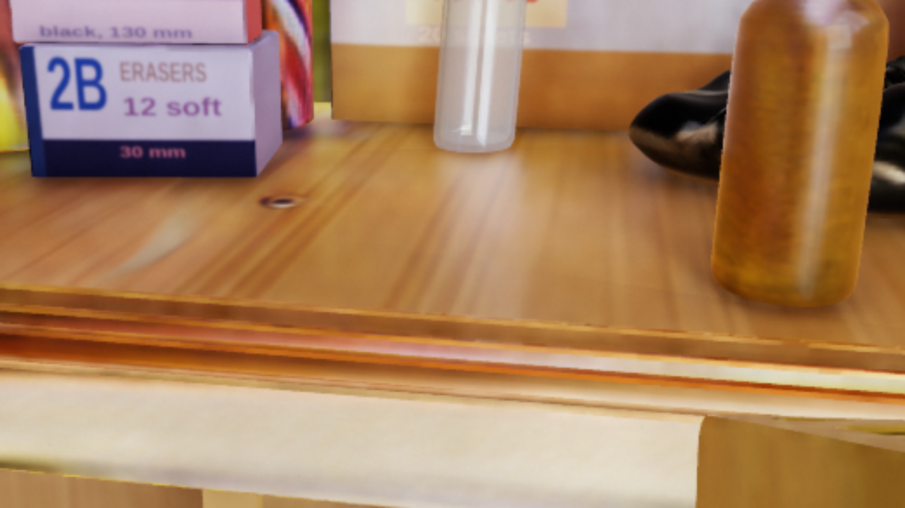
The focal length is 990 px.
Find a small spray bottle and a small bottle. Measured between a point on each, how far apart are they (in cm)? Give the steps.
Small spray bottle: pixel (481, 4), depth ≈ 33.2 cm
Small bottle: pixel (812, 136), depth ≈ 20.4 cm
Offset across the image ≈ 8.2 cm
Depth offset = 33.2 - 20.4 = 12.8 cm
Straight-line distance = sqrt(offset across the image^2 + depth offset^2) = sqrt(8.2^2 + 12.8^2) = 15.2 cm
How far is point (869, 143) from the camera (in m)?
0.208
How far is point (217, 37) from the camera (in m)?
0.311
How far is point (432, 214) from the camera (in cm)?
28.1
